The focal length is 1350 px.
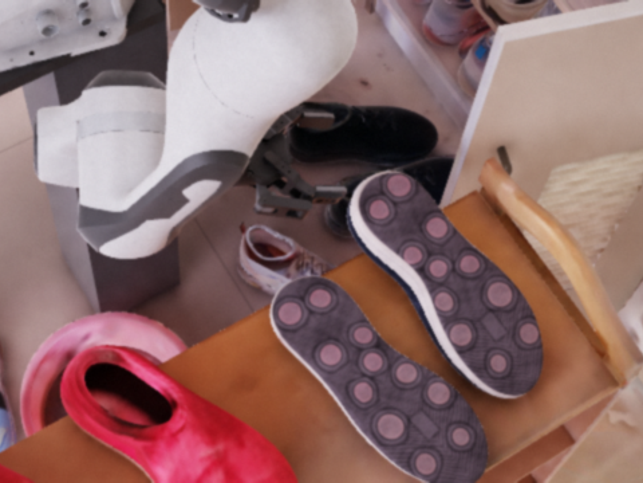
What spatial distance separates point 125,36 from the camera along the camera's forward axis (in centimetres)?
146.1

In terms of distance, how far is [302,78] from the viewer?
103.9 centimetres

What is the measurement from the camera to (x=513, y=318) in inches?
51.16

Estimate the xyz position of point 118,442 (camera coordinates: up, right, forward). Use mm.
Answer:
(-180, -182, 1211)

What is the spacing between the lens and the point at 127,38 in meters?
1.496

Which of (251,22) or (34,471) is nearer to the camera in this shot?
(251,22)

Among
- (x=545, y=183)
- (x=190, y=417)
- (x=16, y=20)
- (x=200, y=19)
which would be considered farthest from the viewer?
(x=545, y=183)

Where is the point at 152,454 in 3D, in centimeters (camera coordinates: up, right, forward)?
(-18.7, -14.9, 119.0)

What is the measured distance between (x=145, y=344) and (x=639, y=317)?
2.447ft

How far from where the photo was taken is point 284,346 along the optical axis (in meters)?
1.323

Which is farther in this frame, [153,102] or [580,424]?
[580,424]

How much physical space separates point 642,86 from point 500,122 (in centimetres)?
15.6

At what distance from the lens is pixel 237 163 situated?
1157 millimetres

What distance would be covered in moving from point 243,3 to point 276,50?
5.9cm

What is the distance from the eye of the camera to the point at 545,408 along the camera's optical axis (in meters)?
1.318

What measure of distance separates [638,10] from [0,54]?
2.134 feet

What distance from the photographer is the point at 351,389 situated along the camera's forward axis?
4.139ft

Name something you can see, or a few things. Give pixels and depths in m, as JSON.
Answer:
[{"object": "shoe", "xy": [452, 307], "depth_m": 1.292}, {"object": "red slipper", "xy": [154, 404], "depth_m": 1.283}]
